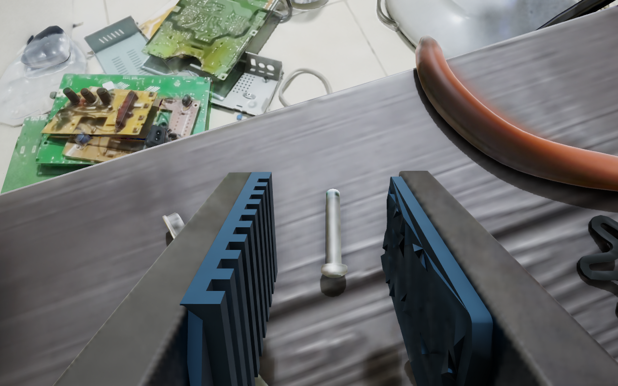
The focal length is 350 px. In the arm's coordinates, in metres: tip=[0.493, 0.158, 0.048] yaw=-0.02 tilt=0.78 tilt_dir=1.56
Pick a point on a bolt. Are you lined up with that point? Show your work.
Bolt: at (332, 239)
Spot straight below the gripper: (326, 251)
Gap right in the picture ≈ 0.002 m
Gap up in the picture ≈ 0.004 m
Picture right, in the arm's axes = (cos(yaw), sin(yaw)) = (cos(-0.02), sin(-0.02)) = (1.000, -0.020)
Picture up, in the arm's axes = (-sin(yaw), cos(yaw)) = (0.020, 1.000)
Move = gap right · picture right + gap up · picture up = 0.002 · (1.000, -0.020) + 0.004 · (0.020, 1.000) = (0.002, 0.004) m
Goal = tip + move = (0.493, 0.158) + (0.002, 0.004) = (0.495, 0.162) m
Length of the move = √(0.002² + 0.004²) = 0.004 m
Lined up (within 0.02 m)? 0.004 < 0.02, so yes
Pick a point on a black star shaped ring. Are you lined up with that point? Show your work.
Black star shaped ring: at (597, 219)
Spot straight below the gripper: (326, 251)
Gap right in the picture ≈ 0.079 m
Gap up in the picture ≈ 0.010 m
Picture right, in the arm's axes = (cos(yaw), sin(yaw)) = (cos(-0.02), sin(-0.02)) = (1.000, -0.020)
Picture up, in the arm's axes = (-sin(yaw), cos(yaw)) = (0.020, 1.000)
Move = gap right · picture right + gap up · picture up = 0.079 · (1.000, -0.020) + 0.010 · (0.020, 1.000) = (0.079, 0.008) m
Goal = tip + move = (0.493, 0.158) + (0.079, 0.008) = (0.572, 0.166) m
Length of the move = √(0.079² + 0.008²) = 0.079 m
Lined up (within 0.02 m)? 0.079 ≥ 0.02, so no
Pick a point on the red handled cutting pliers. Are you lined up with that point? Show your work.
Red handled cutting pliers: at (552, 159)
Spot straight below the gripper: (326, 251)
Gap right in the picture ≈ 0.066 m
Gap up in the picture ≈ 0.026 m
Picture right, in the arm's axes = (cos(yaw), sin(yaw)) = (cos(-0.02), sin(-0.02)) = (1.000, -0.020)
Picture up, in the arm's axes = (-sin(yaw), cos(yaw)) = (0.020, 1.000)
Move = gap right · picture right + gap up · picture up = 0.066 · (1.000, -0.020) + 0.026 · (0.020, 1.000) = (0.067, 0.025) m
Goal = tip + move = (0.493, 0.158) + (0.067, 0.025) = (0.560, 0.183) m
Length of the move = √(0.067² + 0.025²) = 0.072 m
Lined up (within 0.02 m)? 0.072 ≥ 0.02, so no
